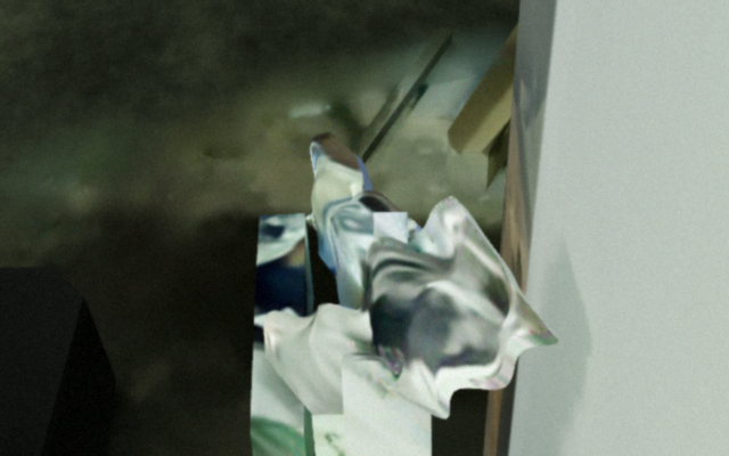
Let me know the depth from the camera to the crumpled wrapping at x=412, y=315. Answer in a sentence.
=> It's roughly 341 mm from the lens.
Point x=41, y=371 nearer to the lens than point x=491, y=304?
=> no
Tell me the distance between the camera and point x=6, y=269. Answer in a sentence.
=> The depth is 1534 mm.
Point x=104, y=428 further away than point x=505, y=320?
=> yes
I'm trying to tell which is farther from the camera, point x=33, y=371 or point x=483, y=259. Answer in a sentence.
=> It's point x=33, y=371.
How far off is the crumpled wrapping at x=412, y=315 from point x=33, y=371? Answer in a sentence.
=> That's roughly 1173 mm.
